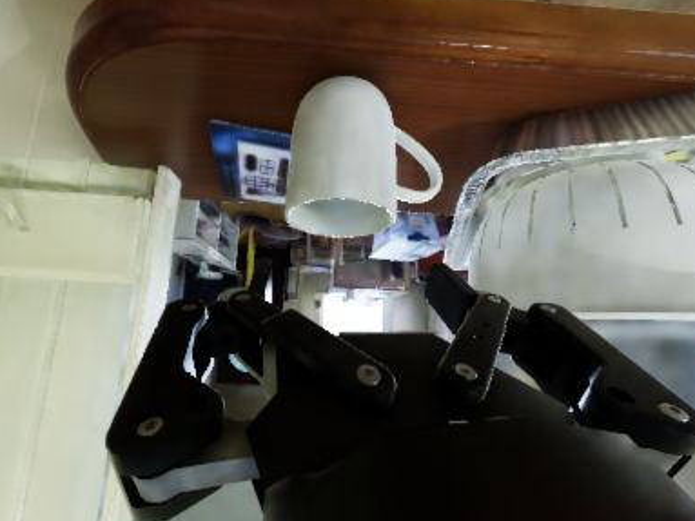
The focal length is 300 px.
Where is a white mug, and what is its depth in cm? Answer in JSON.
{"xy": [343, 175], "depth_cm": 18.9}
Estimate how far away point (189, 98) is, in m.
0.247
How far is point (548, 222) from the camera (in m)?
0.253
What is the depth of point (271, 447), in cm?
6.4
